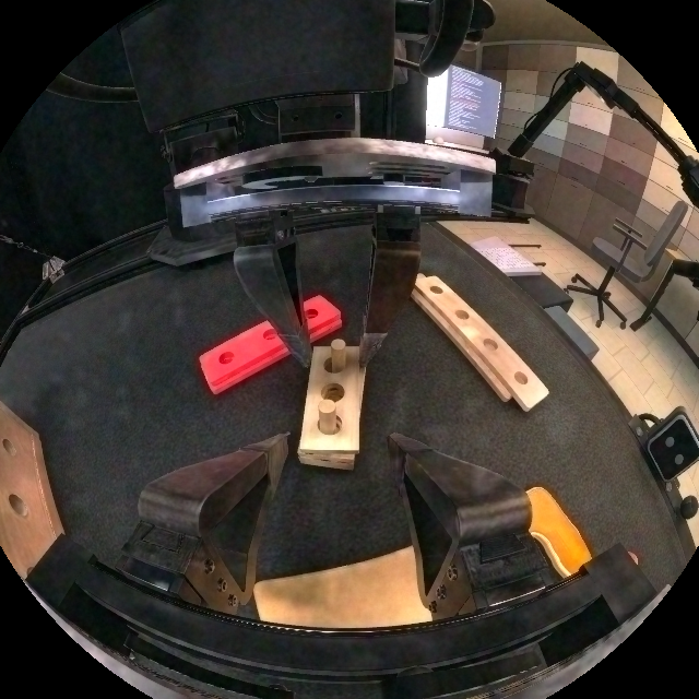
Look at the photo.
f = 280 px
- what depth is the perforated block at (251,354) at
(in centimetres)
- 18.1 cm.
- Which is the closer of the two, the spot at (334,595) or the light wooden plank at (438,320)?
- The spot at (334,595).
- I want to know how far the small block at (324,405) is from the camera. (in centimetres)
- 12.3 cm.
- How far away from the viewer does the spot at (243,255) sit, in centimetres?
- 11.2 cm.
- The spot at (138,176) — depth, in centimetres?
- 34.0 cm.
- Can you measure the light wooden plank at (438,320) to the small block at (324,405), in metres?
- 0.132 m.
